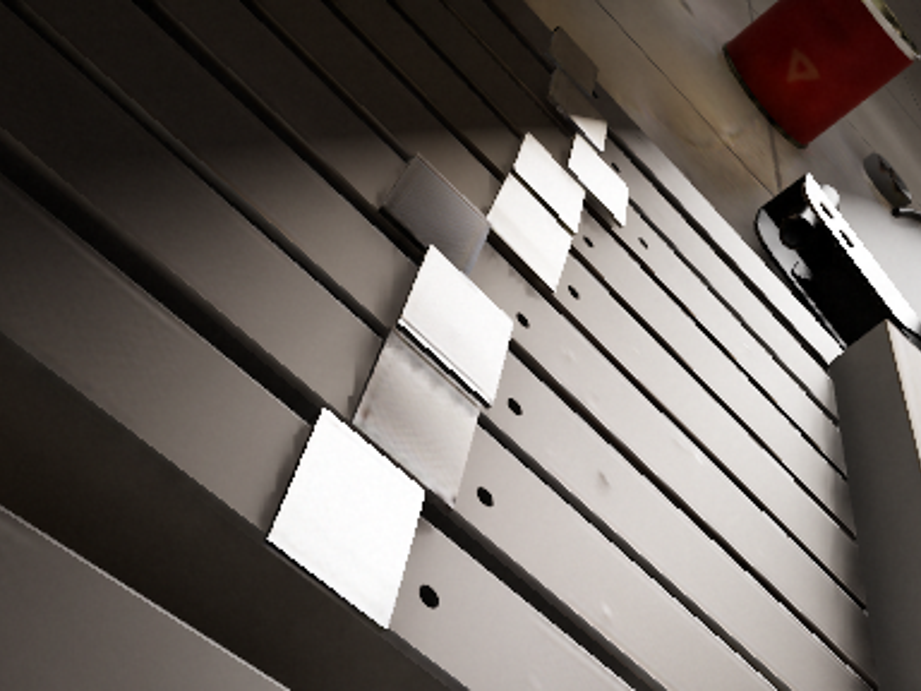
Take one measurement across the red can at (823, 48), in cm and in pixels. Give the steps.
Actual size ≈ 7.1 cm
Edges: (753, 105), (870, 12)
Size in the image = √((870 - 753)² + (105 - 12)²) = 149 px
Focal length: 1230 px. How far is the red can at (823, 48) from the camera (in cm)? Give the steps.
Distance = focal length × actual size / size in the image = 1230 × 7.1 / 149 = 58.6 cm
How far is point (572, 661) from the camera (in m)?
0.174
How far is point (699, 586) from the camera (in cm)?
21.6
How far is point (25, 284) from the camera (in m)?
0.136
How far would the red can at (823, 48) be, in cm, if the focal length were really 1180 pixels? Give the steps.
Distance = focal length × actual size / size in the image = 1180 × 7.1 / 149 = 56.2 cm
